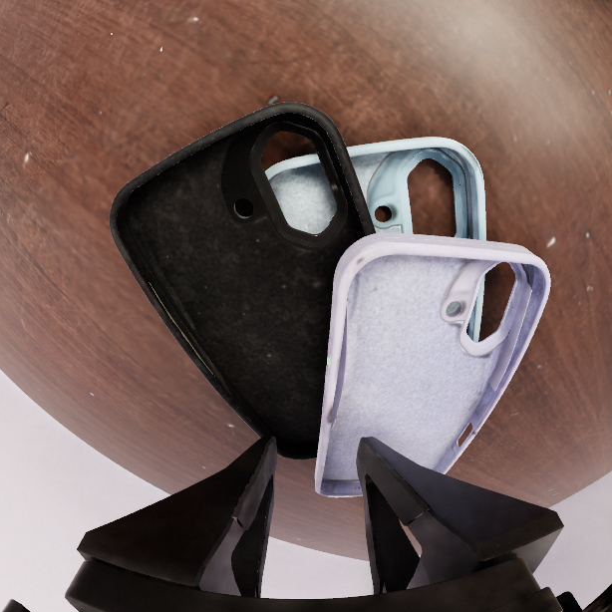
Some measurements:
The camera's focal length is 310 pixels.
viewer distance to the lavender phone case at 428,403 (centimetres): 12.0
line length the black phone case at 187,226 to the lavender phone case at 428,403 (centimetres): 11.6
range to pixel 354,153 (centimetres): 8.3
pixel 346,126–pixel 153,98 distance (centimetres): 7.2
